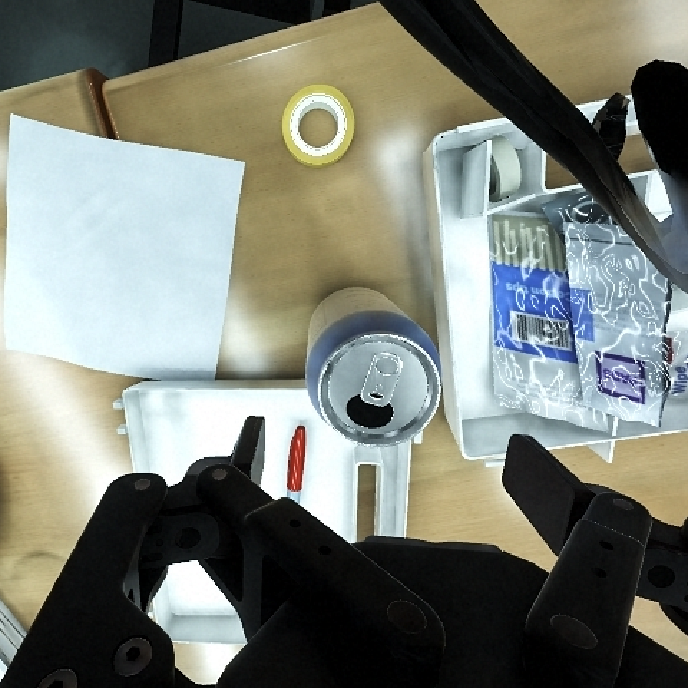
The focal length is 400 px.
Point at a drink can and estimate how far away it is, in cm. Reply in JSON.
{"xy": [379, 384], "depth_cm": 17.8}
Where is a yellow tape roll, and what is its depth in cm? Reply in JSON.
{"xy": [293, 119], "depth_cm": 25.0}
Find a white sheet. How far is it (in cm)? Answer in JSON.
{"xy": [91, 202], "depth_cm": 27.6}
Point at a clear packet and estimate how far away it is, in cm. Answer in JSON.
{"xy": [635, 379], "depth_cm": 24.6}
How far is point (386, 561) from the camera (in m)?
0.083
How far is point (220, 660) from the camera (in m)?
0.385
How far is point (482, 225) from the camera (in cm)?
26.8
